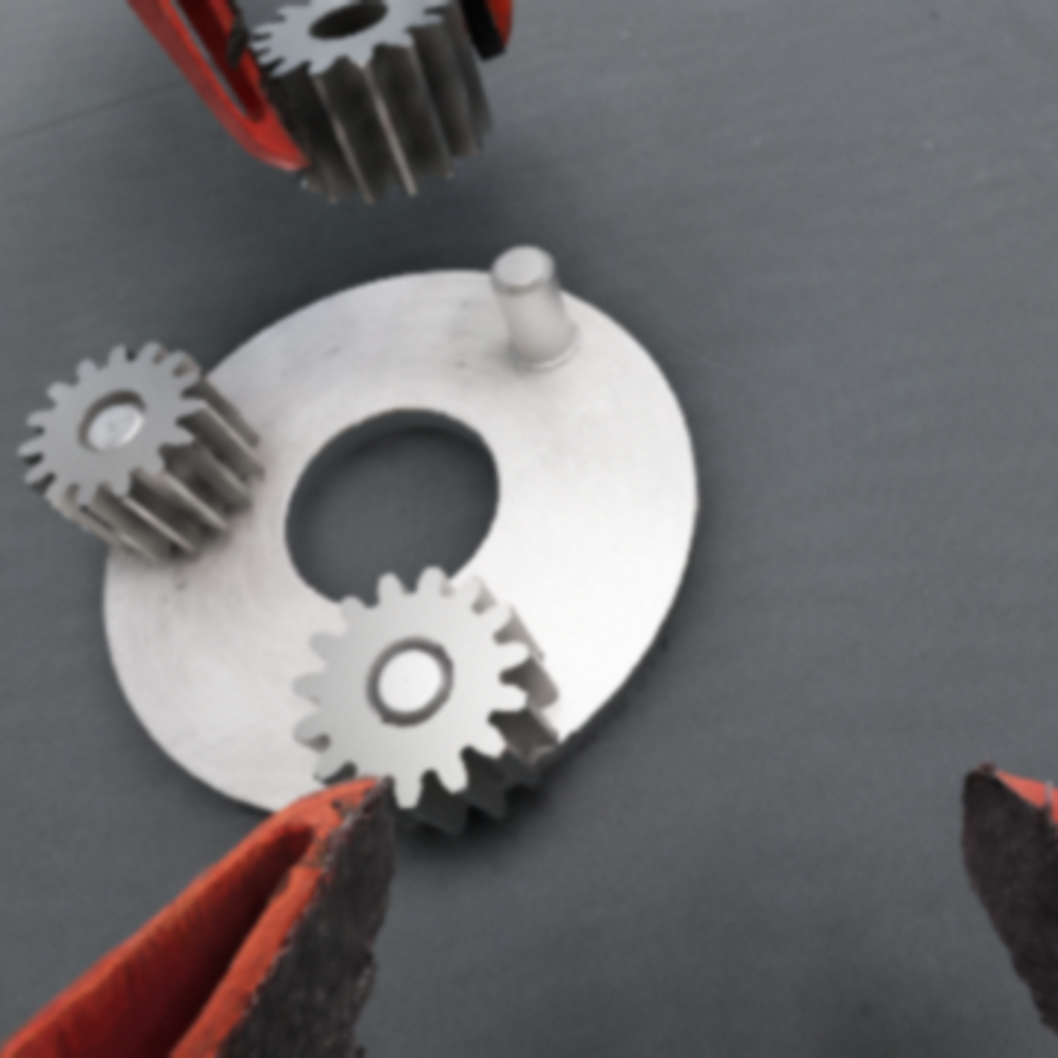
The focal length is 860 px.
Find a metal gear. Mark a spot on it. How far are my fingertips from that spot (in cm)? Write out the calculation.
Where the fingertips would meet: at (675, 867), depth ≈ 8.5 cm
Metal gear: at (177, 483), depth ≈ 17.9 cm
Ahead = object depth - fingertip depth = 17.9 - 8.5 = 9.4 cm
Right of the fingertips ≈ -9.4 cm
Down from the fingertips ≈ -4.3 cm
Total distance = sqrt(ahead^2 + right^2 + down^2) = sqrt(9.4^2 + (-9.4)^2 + (-4.3)^2) = 14.0 cm
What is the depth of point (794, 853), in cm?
15.5
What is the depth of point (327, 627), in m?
0.18
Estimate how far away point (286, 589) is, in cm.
18.8
